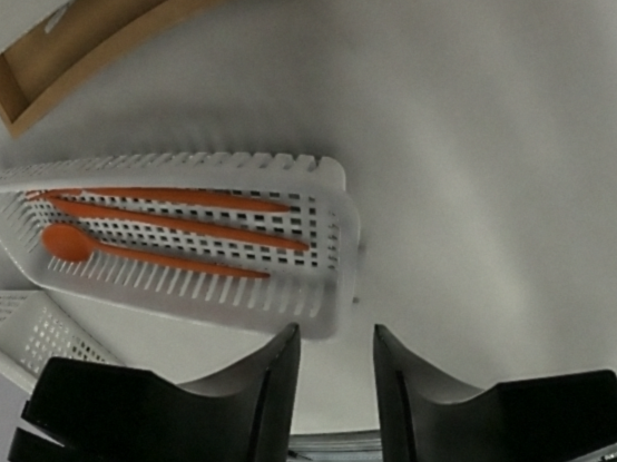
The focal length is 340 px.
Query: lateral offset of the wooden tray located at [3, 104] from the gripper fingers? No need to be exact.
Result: 18 cm to the left.
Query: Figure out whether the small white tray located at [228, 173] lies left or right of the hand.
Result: Left.
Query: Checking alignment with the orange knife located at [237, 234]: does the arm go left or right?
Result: Left.
